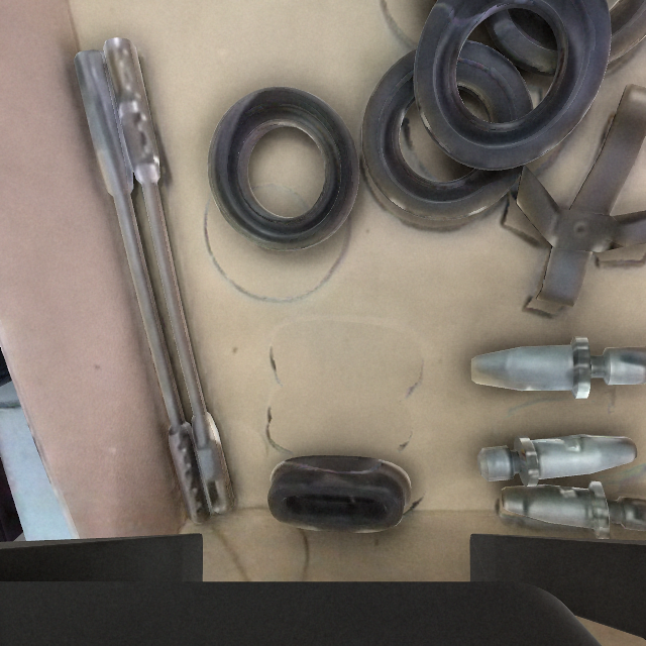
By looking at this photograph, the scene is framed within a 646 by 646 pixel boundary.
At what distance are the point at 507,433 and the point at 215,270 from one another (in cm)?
11.1

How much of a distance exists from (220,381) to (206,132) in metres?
0.083

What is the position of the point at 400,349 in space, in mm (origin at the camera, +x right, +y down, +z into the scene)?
(25, 9, 151)

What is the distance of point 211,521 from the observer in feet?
0.597

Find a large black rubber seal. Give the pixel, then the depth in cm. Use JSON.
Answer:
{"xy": [319, 120], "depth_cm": 12.7}

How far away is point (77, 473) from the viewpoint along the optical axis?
0.133 meters

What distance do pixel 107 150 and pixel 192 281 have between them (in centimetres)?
4.6

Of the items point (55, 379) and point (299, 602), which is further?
point (55, 379)

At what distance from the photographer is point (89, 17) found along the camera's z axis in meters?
0.138

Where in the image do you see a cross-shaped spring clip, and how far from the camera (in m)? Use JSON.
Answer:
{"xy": [593, 233], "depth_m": 0.127}

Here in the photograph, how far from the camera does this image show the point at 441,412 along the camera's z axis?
0.155 m

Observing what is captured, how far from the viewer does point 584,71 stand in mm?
109

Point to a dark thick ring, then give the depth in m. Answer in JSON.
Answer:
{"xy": [373, 481], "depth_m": 0.151}

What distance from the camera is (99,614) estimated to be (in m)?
0.033

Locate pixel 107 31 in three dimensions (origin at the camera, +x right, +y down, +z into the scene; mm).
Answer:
(-64, -87, 138)

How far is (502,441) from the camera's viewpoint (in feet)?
0.506

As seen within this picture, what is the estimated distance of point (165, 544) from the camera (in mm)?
84

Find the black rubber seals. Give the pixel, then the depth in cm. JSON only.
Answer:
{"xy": [395, 174], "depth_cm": 13.1}

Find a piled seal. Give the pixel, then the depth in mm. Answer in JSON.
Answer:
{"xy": [543, 124], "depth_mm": 115}

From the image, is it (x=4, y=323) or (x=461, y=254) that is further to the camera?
(x=461, y=254)

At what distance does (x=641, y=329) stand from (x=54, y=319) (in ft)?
0.554

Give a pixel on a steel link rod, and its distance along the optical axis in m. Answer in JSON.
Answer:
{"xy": [125, 70], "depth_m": 0.132}
